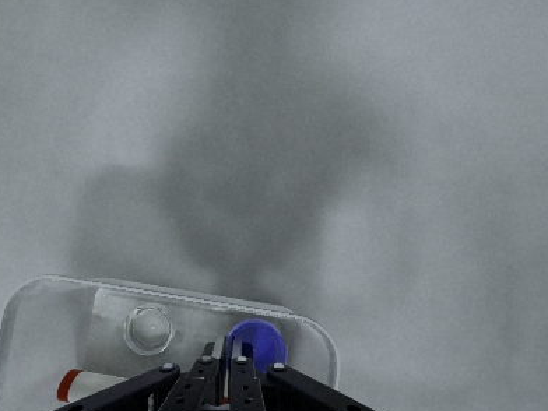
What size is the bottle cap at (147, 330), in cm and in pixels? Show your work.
Physical size ≈ 3.5 cm
Edges: (130, 347), (169, 309)
Size in pixels = sqrt((169 - 130)^2 + (347 - 309)^2) = 54 px
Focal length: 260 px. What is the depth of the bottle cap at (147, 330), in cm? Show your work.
Distance from the camera = focal length * physical size / size in pixels = 260 * 3.5 / 54 = 16.9 cm
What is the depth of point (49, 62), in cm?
19.3
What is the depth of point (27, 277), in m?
0.188
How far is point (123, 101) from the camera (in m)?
0.191
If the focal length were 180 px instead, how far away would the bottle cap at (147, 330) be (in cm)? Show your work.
Distance from the camera = focal length * physical size / size in pixels = 180 * 3.5 / 54 = 11.7 cm
